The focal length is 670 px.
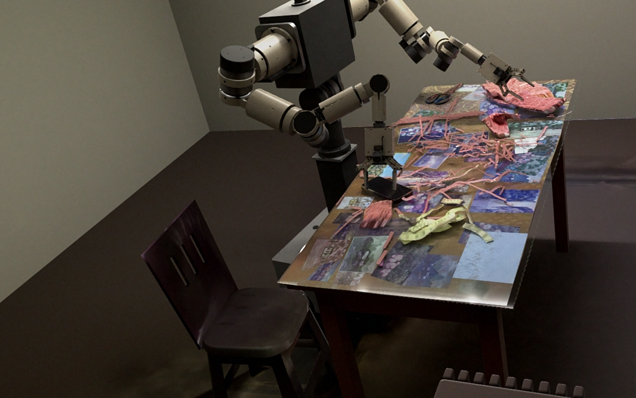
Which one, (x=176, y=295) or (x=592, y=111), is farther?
(x=592, y=111)

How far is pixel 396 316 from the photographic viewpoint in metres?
2.79

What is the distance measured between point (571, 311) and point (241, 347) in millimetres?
1296

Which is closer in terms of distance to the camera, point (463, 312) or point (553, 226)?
point (463, 312)

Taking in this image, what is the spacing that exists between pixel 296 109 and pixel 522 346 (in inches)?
48.22

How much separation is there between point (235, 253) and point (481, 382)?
243.6 cm

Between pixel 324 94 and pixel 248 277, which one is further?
pixel 248 277

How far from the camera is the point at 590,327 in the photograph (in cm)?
248.8

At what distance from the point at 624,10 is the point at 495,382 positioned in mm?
3082

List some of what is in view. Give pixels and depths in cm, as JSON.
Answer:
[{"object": "yellow strip", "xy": [422, 226], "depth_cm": 186.5}, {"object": "pink textured mat", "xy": [534, 101], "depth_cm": 242.4}, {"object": "dark seat", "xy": [260, 325], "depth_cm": 224.0}]

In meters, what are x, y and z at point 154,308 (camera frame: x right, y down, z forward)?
(-0.788, 0.527, 3.232)

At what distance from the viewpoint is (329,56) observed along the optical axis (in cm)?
242.1

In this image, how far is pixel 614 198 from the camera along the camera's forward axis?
10.505ft

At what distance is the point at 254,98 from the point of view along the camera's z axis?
6.968ft

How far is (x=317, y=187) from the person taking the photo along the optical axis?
3.99 metres

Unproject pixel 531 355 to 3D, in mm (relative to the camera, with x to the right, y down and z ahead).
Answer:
(774, 565, 2429)

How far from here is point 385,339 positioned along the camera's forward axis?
2.68 m

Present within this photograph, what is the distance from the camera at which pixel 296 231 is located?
141.10 inches
